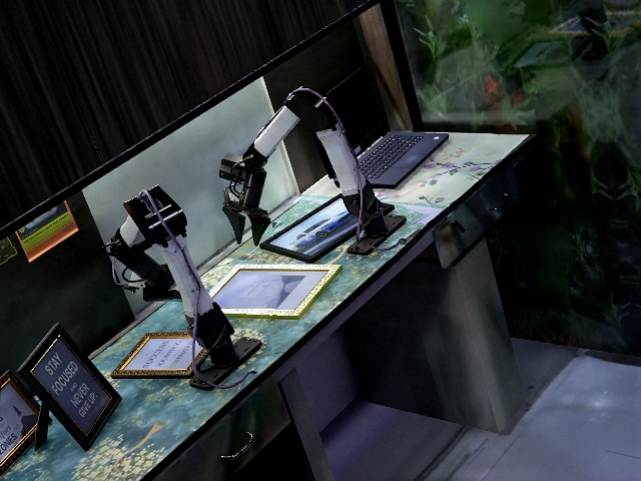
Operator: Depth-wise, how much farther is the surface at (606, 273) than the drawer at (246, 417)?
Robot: Roughly 3.1 ft farther from the camera.
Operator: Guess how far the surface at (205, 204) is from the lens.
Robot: Somewhere near 10.4 ft.
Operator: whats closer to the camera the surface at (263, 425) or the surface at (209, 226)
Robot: It's the surface at (263, 425).
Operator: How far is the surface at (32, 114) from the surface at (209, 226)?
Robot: My estimate is 3.3 ft.
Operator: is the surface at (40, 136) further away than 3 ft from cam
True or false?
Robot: true
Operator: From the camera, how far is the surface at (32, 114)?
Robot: The surface at (32, 114) sits about 7.4 ft away.
